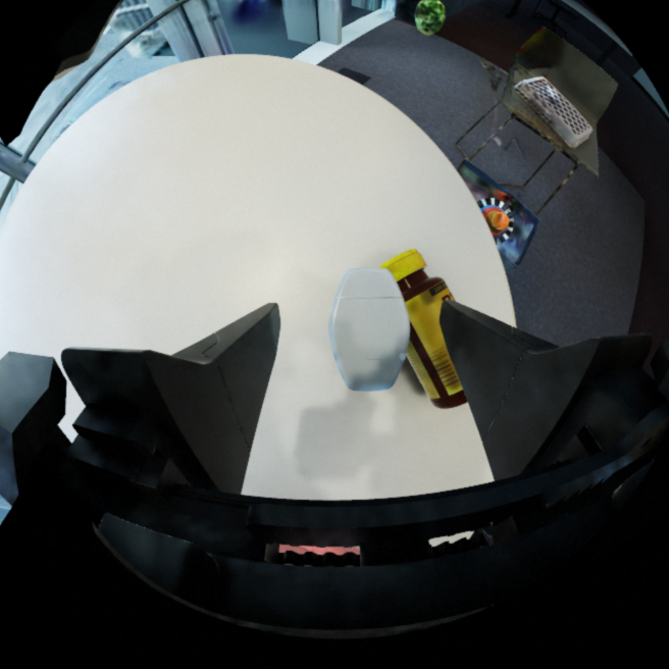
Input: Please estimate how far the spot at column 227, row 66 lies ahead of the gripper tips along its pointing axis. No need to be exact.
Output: 28 centimetres
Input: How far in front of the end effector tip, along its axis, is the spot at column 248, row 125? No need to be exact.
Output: 20 centimetres
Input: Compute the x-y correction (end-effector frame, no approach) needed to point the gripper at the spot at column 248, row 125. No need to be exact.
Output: left 10 centimetres, up 11 centimetres
